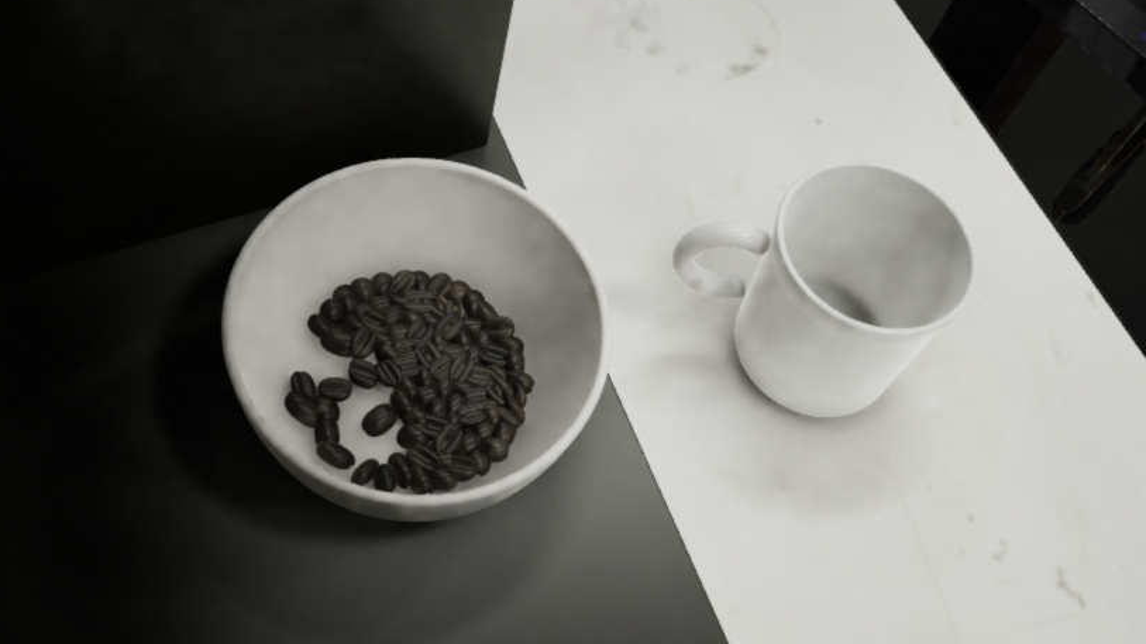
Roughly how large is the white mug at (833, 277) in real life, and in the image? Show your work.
Real size: about 9.7 cm
Opposite edges: (737, 348), (944, 197)
Apparent size = sqrt((944 - 737)^2 + (348 - 197)^2) = 256 px
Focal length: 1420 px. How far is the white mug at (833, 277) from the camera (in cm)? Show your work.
Depth = focal length * real size / apparent size = 1420 * 9.7 / 256 = 53.8 cm
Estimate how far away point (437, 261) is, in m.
0.48
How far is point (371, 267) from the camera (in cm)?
47.8
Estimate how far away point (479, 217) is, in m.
0.47
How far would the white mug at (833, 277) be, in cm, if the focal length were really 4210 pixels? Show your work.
Depth = focal length * real size / apparent size = 4210 * 9.7 / 256 = 159.5 cm
